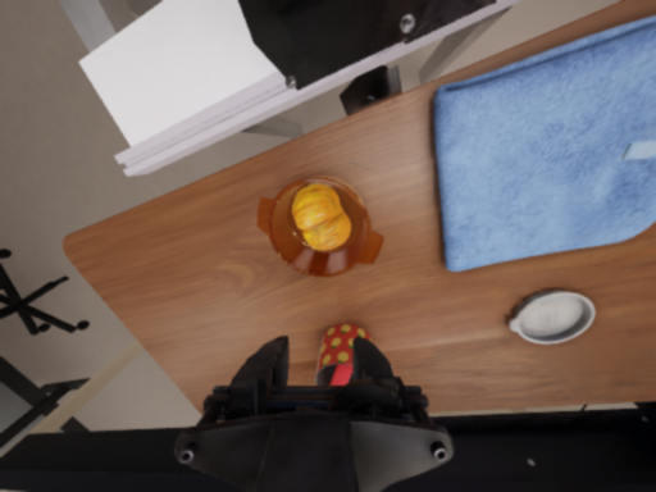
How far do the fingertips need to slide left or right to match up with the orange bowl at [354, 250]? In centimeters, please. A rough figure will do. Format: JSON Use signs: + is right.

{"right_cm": 3}

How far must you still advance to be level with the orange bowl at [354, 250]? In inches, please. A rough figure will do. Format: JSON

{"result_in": 2}

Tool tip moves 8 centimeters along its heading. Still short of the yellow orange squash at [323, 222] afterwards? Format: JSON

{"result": false}

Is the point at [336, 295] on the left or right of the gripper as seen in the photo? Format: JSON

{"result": "right"}

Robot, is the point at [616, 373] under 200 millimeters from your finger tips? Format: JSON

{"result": false}

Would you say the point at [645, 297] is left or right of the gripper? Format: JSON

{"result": "right"}

